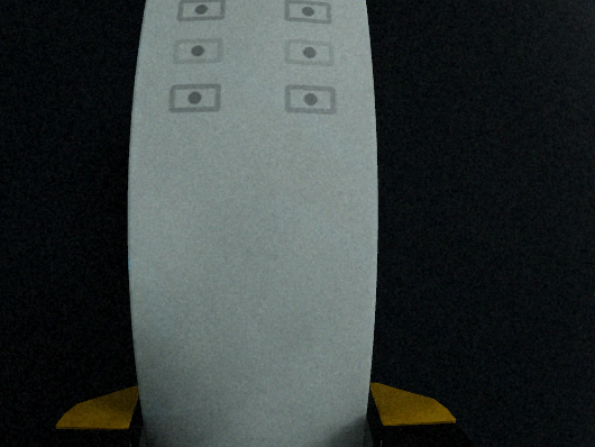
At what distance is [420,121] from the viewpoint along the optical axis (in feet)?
0.70

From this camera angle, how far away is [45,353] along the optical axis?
183mm

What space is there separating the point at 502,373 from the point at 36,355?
0.34m

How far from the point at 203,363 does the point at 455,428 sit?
64 mm

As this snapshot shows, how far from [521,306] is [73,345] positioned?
31.4 cm

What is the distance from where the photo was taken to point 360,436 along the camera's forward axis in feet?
0.28

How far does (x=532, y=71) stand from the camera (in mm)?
228

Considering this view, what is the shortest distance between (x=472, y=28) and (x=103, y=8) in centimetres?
26.3

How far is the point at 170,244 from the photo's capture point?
0.08 metres

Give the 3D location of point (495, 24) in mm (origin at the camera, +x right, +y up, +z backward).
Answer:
(159, 159, -223)

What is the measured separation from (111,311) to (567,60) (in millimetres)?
413

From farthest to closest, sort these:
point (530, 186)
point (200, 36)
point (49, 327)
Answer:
point (530, 186) > point (49, 327) > point (200, 36)

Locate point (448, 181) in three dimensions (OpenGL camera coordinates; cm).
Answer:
(9.8, 2.8, -21.6)

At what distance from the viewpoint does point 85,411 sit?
0.231 feet

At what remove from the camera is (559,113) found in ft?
0.76

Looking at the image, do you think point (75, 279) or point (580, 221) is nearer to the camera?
point (75, 279)

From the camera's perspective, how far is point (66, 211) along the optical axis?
185mm

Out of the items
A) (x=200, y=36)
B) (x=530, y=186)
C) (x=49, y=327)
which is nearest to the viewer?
(x=200, y=36)

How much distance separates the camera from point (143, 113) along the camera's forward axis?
77mm

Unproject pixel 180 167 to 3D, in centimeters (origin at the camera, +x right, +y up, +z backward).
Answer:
(-2.7, 1.3, -7.9)

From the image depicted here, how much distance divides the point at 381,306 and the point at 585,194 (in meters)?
0.21

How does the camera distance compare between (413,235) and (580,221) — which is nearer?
(413,235)

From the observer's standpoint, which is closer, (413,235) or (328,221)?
(328,221)
